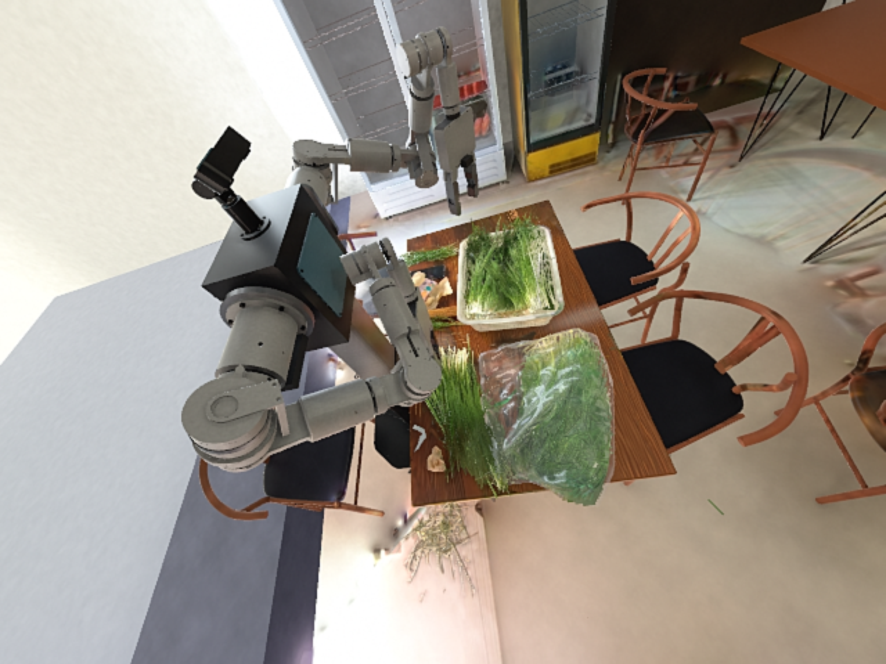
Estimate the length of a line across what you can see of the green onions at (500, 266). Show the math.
Real size ≈ 31.7 cm
Edge pixels: (465, 269), (549, 263)
Apparent size = √((549 − 465)² + (269 − 263)²) = 84 px
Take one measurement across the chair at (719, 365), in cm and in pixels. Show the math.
Real size ≈ 52.2 cm
Edge pixels: (683, 289), (756, 443)
Apparent size = √((756 − 683)² + (443 − 289)²) = 170 px
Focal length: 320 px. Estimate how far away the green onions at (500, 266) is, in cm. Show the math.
Depth = focal length × real size / apparent size = 320 × 31.7 / 84 = 120.8 cm
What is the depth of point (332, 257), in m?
0.83
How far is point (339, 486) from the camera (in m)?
1.32
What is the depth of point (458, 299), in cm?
113.6
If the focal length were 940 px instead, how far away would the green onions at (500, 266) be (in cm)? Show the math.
Depth = focal length × real size / apparent size = 940 × 31.7 / 84 = 354.7 cm
